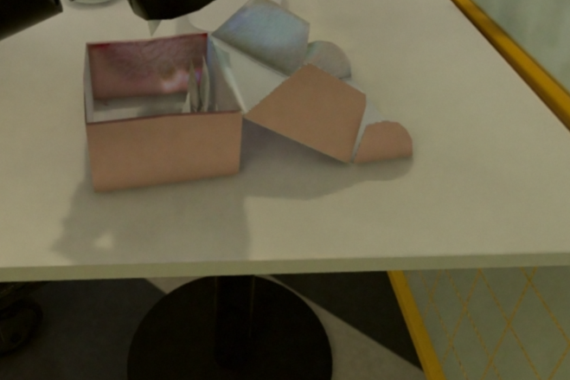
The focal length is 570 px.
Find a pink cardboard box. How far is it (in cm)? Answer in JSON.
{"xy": [284, 67], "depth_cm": 74.7}
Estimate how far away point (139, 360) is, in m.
1.20
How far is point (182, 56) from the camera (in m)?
0.69
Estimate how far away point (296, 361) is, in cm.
122.4
